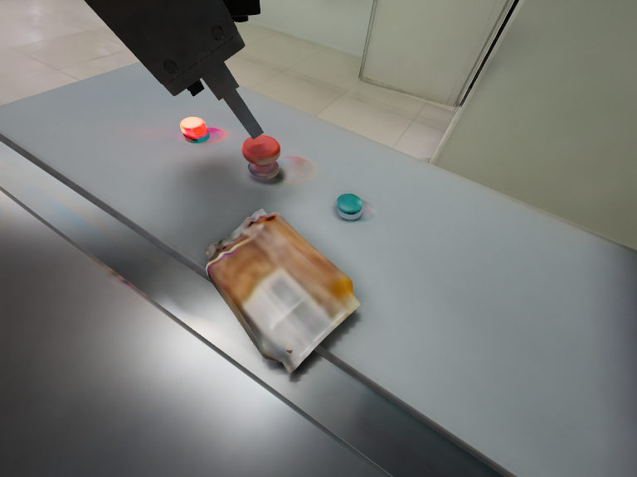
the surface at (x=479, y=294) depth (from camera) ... 21.0 centimeters
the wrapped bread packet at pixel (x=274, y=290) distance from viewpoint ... 16.7 centimeters
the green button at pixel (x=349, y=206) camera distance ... 23.9 centimeters
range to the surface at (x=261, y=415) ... 11.8 centimeters
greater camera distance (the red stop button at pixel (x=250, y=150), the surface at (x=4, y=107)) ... The surface at (x=4, y=107)
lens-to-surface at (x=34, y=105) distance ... 30.9 centimeters
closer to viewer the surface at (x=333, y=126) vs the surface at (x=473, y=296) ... The surface at (x=473, y=296)
